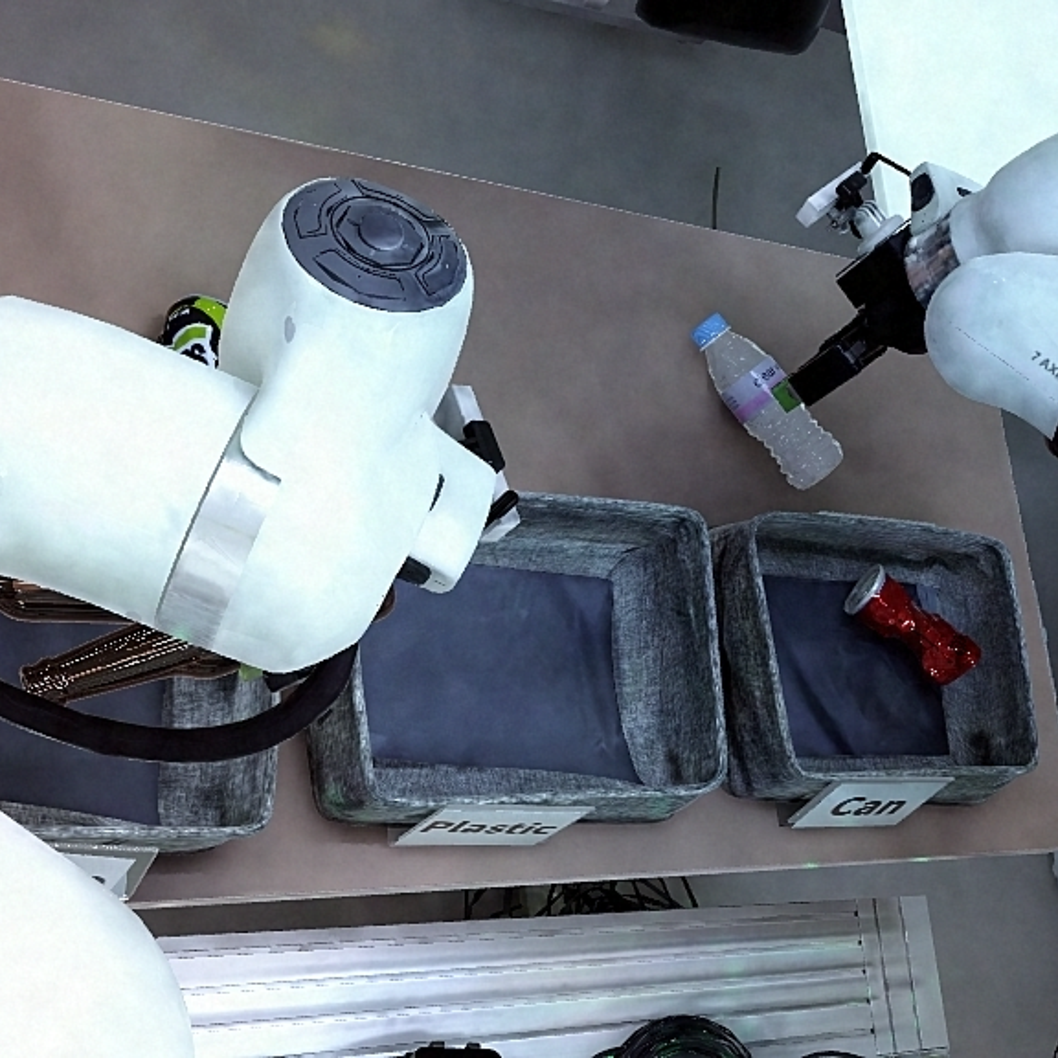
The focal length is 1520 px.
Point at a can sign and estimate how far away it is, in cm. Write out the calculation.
Pixel: (832, 801)
Edges: (775, 803), (927, 800)
Size in the image = √((927 - 775)² + (803 - 800)²) = 152 px
Physical size ≈ 12.9 cm
Distance = focal length · physical size / size in the image = 1520 · 12.9 / 152 = 129.0 cm
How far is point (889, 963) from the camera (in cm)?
140.5
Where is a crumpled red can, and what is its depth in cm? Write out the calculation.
Pixel: (957, 651)
Edges: (858, 580), (964, 673)
Size in the image = √((964 - 858)² + (673 - 580)²) = 141 px
Physical size ≈ 12.1 cm
Distance = focal length · physical size / size in the image = 1520 · 12.1 / 141 = 130.4 cm
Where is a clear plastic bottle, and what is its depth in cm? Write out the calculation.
Pixel: (742, 379)
Edges: (714, 336), (824, 477)
Size in the image = √((824 - 714)² + (477 - 336)²) = 179 px
Physical size ≈ 15.3 cm
Distance = focal length · physical size / size in the image = 1520 · 15.3 / 179 = 129.9 cm
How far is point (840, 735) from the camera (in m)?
1.272
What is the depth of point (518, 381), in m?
1.221
